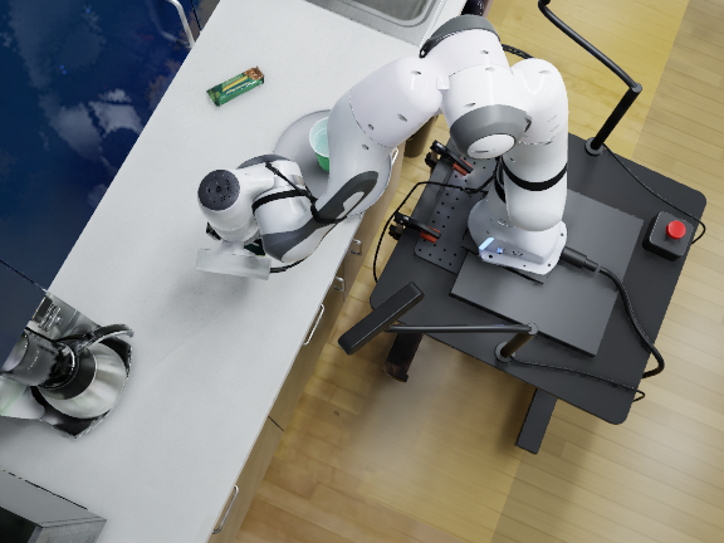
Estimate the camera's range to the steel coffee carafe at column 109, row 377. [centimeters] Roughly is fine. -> About 145 centimeters.
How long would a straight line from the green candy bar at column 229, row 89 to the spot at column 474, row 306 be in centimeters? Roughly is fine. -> Around 73 centimeters.
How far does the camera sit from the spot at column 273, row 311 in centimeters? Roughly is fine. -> About 159 centimeters from the camera.
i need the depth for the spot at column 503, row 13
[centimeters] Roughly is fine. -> 279 centimeters, roughly.
